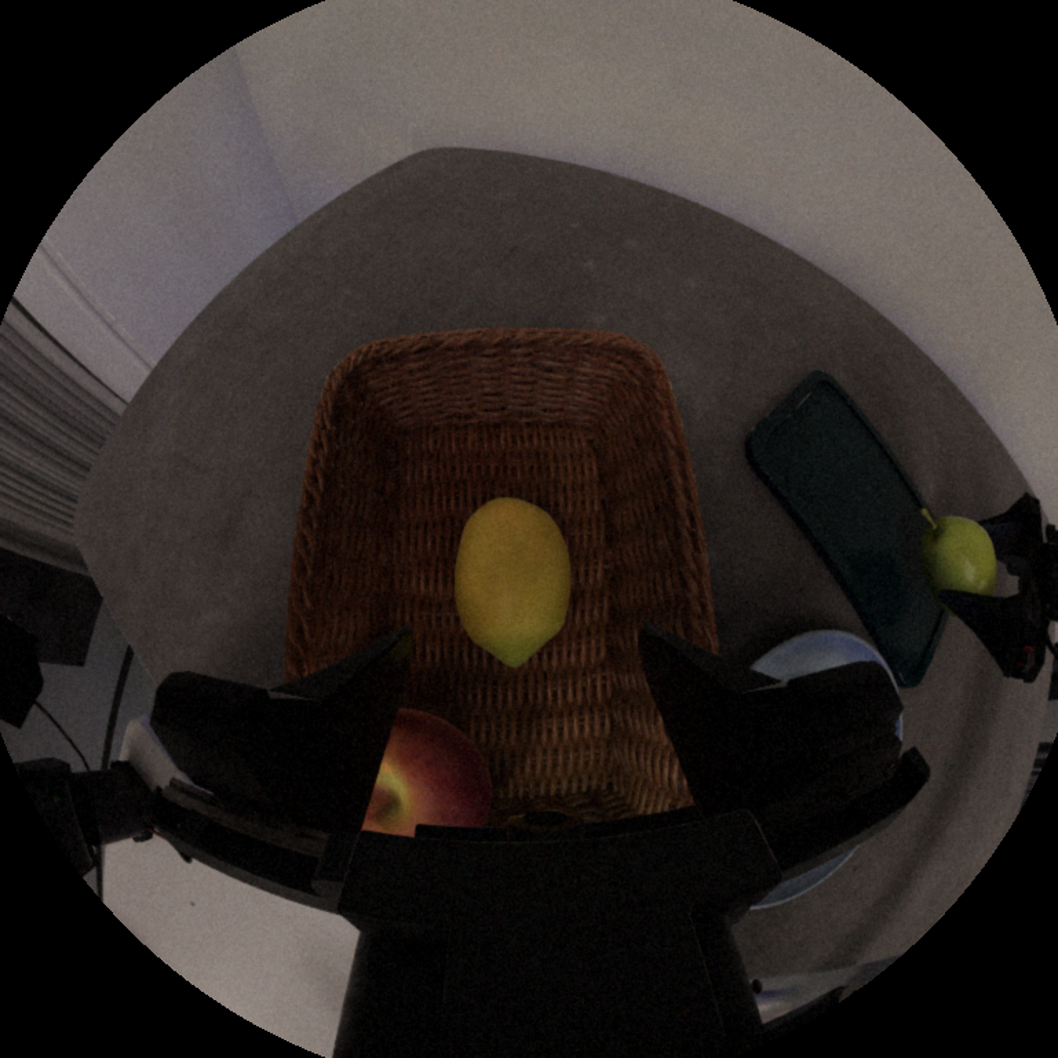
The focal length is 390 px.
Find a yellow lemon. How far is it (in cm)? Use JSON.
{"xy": [493, 599], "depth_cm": 15.5}
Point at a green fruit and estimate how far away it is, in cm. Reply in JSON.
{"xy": [965, 551], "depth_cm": 14.8}
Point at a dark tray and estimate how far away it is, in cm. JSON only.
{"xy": [835, 460], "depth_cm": 24.8}
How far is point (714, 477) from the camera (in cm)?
24.7
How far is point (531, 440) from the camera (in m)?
0.240
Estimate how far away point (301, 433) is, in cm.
25.5
